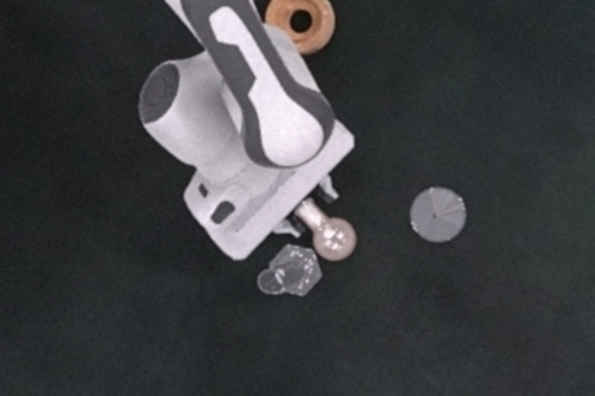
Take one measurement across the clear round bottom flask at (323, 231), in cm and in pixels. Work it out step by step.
Physical size: about 8.5 cm
Endpoints: (295, 213), (352, 250)
Size in pixels = sqrt((352 - 295)^2 + (250 - 213)^2) = 68 px
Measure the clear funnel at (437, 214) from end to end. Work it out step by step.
Physical size: about 6.5 cm
Endpoints: (419, 233), (457, 195)
Size in pixels = sqrt((457 - 419)^2 + (233 - 195)^2) = 54 px
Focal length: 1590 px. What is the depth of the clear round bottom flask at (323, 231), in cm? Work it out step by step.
Distance = focal length * physical size / size in pixels = 1590 * 8.5 / 68 = 198.8 cm
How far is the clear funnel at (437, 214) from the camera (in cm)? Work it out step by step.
Distance = focal length * physical size / size in pixels = 1590 * 6.5 / 54 = 191.4 cm
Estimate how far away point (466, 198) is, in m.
1.885
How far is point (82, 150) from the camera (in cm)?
197.1
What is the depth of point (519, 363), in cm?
187.9
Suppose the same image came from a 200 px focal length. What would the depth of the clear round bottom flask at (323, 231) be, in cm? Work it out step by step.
Distance = focal length * physical size / size in pixels = 200 * 8.5 / 68 = 25.0 cm
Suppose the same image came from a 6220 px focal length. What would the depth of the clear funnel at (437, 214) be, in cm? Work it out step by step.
Distance = focal length * physical size / size in pixels = 6220 * 6.5 / 54 = 748.7 cm
